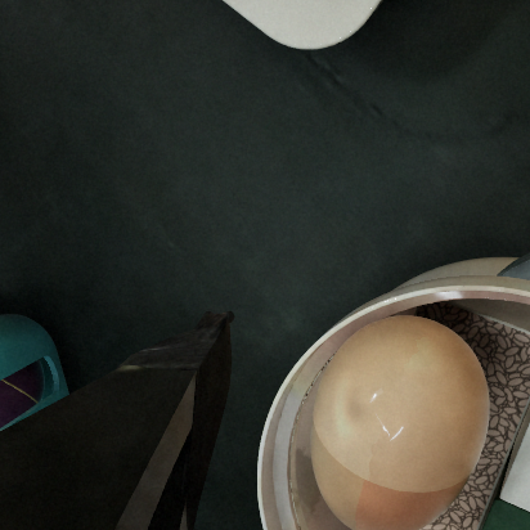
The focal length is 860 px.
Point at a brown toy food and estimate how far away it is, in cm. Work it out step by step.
Location: (409, 392)
Endpoints: (322, 375), (487, 430)
Size in the image = √((487 - 322)² + (430 - 375)²) = 174 px
True size ≈ 4.0 cm
Distance from the camera = focal length · true size / size in the image = 860 · 4.0 / 174 = 19.8 cm
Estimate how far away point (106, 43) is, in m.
0.275
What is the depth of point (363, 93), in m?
0.249
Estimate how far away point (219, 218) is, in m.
0.274
